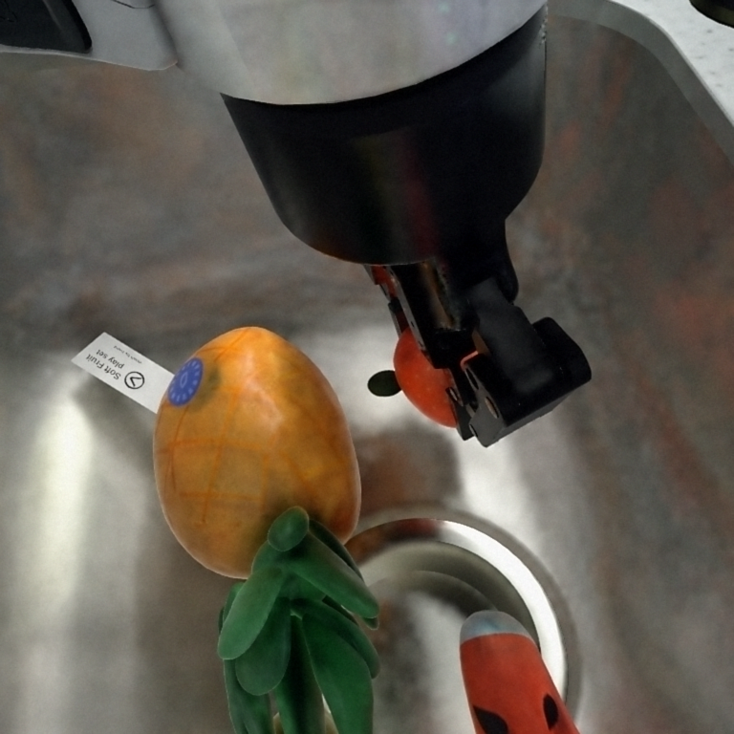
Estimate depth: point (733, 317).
8.9 inches
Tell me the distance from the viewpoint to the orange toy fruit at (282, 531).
8.0 inches
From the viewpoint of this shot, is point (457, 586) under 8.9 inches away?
nope
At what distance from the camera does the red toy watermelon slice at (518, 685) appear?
8.2 inches
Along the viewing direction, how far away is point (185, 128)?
11.5 inches
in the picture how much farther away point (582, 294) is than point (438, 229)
7.4 inches
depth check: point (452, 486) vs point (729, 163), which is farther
point (452, 486)
